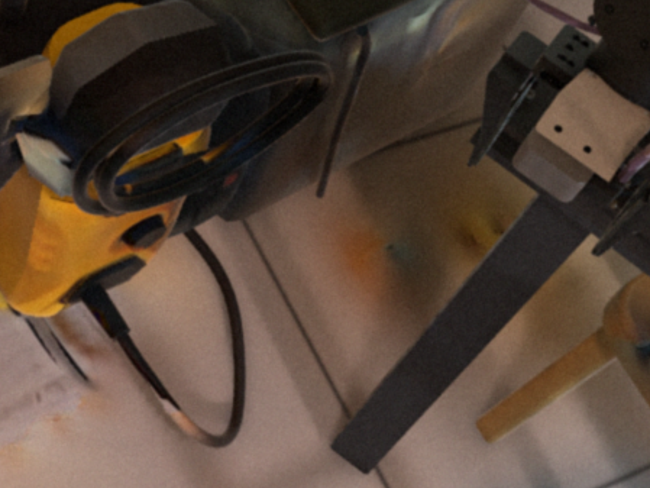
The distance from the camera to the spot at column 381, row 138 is 2.15m.
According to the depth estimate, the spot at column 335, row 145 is 1.96m from the camera.
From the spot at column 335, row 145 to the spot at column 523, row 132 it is 0.59m.
